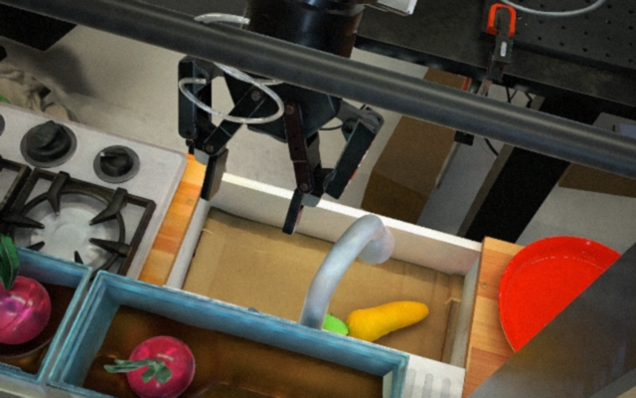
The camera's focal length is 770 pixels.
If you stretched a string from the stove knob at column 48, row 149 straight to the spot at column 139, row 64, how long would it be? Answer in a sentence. The estimated distance from the spot at column 139, row 64 to the stove knob at column 48, row 149 is 85.7 cm.
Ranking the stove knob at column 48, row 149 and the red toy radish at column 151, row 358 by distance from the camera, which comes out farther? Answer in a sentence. Out of the stove knob at column 48, row 149 and the red toy radish at column 151, row 358, the one further from the camera is the stove knob.
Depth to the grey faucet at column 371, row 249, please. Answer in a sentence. The grey faucet at column 371, row 249 sits 67.2 cm from the camera.
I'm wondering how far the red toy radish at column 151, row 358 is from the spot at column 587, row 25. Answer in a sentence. Between the spot at column 587, row 25 and the red toy radish at column 151, row 358, the distance is 59.0 cm.
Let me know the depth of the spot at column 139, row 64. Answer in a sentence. The distance between the lens and the spot at column 139, row 64 is 165.2 cm.
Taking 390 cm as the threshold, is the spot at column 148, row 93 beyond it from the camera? no
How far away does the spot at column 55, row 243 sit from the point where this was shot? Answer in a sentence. The spot at column 55, row 243 lies at roughly 78.5 cm from the camera.
